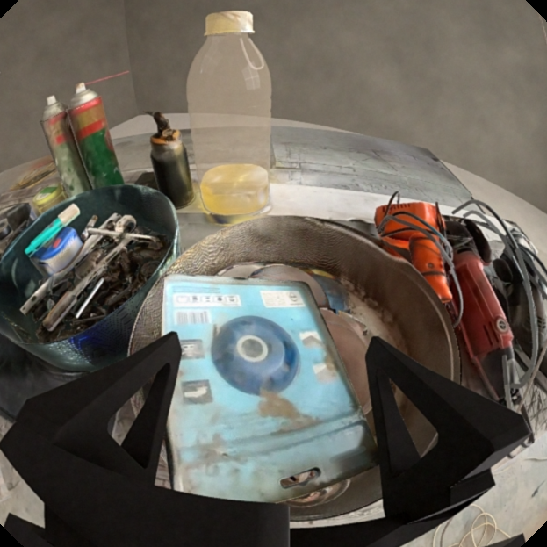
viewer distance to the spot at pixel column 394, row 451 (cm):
8
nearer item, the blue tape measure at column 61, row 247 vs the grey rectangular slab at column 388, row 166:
blue tape measure
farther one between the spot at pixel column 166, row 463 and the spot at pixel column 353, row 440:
spot at pixel column 353, row 440
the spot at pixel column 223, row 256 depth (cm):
30
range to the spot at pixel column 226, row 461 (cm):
13
